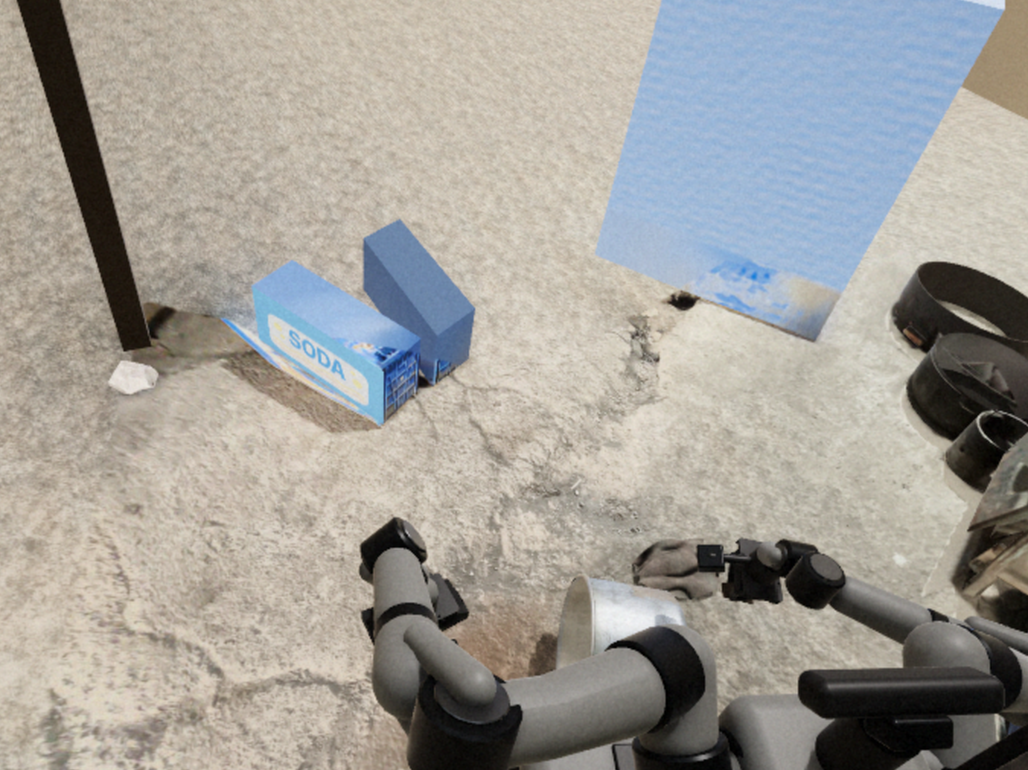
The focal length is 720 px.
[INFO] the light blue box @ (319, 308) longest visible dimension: 0.50 m
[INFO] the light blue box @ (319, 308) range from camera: 1.82 m
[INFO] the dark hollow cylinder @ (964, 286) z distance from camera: 2.44 m
